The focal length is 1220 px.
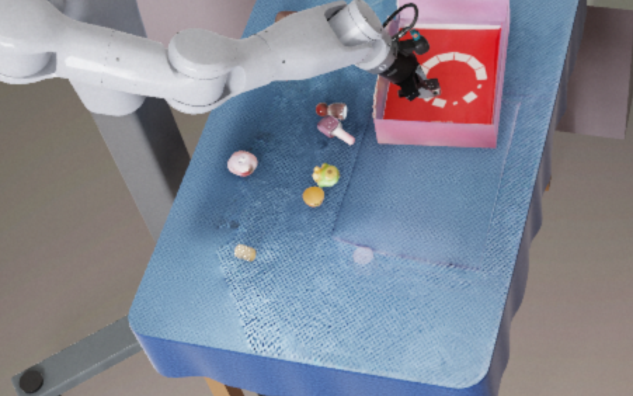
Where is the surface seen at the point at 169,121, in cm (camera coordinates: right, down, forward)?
(-29.3, -15.2, 242.0)

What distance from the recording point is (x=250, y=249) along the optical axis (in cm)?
218.5

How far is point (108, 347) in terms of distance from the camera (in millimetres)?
2851

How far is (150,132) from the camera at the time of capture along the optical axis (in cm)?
234.5

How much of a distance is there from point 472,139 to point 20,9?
85.2 centimetres

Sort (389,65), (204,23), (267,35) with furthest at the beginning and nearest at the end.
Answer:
(204,23) > (389,65) > (267,35)

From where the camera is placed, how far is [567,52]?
2.363 m

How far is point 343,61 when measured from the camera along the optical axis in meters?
2.076

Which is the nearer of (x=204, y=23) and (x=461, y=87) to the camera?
(x=461, y=87)

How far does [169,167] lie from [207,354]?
1.552 ft

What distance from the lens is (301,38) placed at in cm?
201.8

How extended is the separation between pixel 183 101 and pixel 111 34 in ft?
0.504

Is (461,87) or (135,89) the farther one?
(461,87)

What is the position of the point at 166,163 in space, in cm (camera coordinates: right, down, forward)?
(-30.1, -6.9, 243.7)

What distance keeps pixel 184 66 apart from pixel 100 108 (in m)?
0.402

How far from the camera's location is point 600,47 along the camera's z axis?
2.861 meters

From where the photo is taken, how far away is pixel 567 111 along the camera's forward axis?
309.2cm
